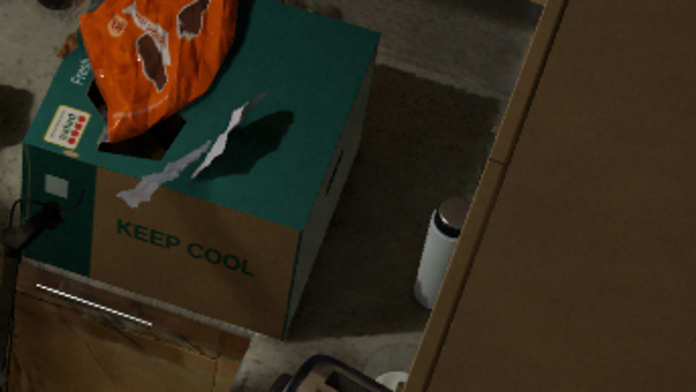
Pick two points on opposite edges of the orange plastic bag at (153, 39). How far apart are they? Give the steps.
Real size: about 24.8 cm
Opposite edges: (89, 59), (237, 13)
Size in the image = sqrt((237 - 89)^2 + (59 - 13)^2) = 155 px
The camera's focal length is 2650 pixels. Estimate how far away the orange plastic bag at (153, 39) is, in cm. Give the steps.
Distance = focal length * real size / size in the image = 2650 * 24.8 / 155 = 424.0 cm
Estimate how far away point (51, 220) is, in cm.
369.4
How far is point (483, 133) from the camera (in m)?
4.41
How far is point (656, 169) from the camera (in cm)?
267.0
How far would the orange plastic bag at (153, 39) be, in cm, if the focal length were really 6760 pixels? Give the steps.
Distance = focal length * real size / size in the image = 6760 * 24.8 / 155 = 1081.6 cm
